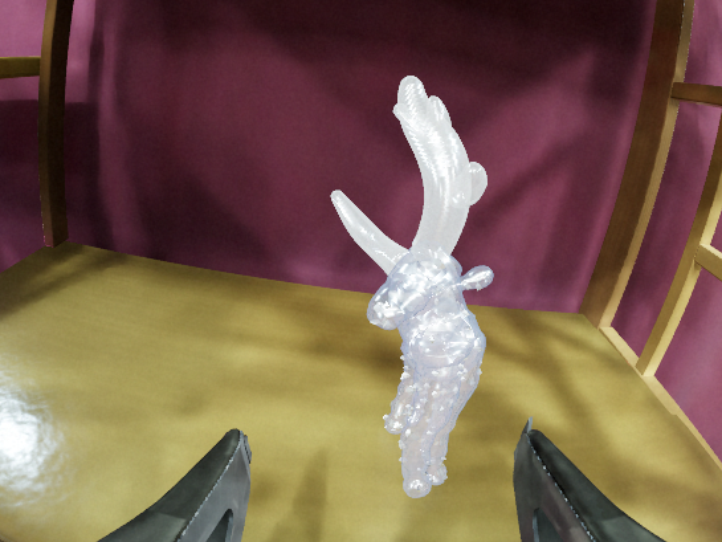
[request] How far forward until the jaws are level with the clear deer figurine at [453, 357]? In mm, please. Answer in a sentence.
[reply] In the gripper's forward direction, the gap from the tips to the clear deer figurine at [453, 357] measures 28 mm.
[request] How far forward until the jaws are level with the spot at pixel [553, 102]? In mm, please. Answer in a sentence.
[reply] In the gripper's forward direction, the gap from the tips to the spot at pixel [553, 102] measures 257 mm.
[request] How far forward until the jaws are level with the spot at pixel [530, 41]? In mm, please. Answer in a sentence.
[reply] In the gripper's forward direction, the gap from the tips to the spot at pixel [530, 41] measures 261 mm.
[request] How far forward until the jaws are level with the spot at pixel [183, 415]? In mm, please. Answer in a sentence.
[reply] In the gripper's forward direction, the gap from the tips to the spot at pixel [183, 415] measures 49 mm.
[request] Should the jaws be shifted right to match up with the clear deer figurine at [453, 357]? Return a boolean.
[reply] True
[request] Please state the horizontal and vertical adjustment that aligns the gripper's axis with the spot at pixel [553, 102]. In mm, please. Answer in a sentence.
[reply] To line the gripper up with the spot at pixel [553, 102] in its own frame, it should move 130 mm right and 49 mm up.
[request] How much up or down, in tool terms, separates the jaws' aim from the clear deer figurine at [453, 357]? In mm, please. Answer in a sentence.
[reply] Looking through the wrist camera, the vertical separation between the gripper's forward line and the clear deer figurine at [453, 357] is 7 mm up.
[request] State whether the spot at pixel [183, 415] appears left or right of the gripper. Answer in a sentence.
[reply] The side of the gripper that the spot at pixel [183, 415] is on is the left.
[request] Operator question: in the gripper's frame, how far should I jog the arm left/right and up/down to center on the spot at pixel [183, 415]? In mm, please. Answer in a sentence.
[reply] In the gripper's frame, pointing the fingers straight at the spot at pixel [183, 415] calls for a shift of 88 mm left and 56 mm down.
